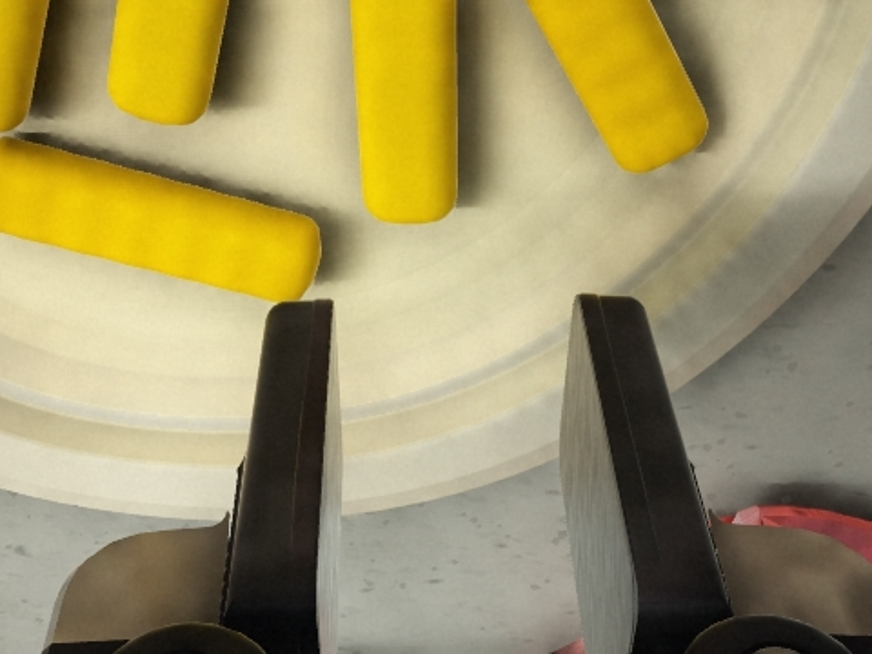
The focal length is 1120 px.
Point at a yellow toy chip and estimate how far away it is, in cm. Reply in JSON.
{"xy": [604, 55], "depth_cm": 13.2}
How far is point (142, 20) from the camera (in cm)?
12.9
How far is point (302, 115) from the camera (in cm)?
14.7
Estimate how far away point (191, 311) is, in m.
0.165
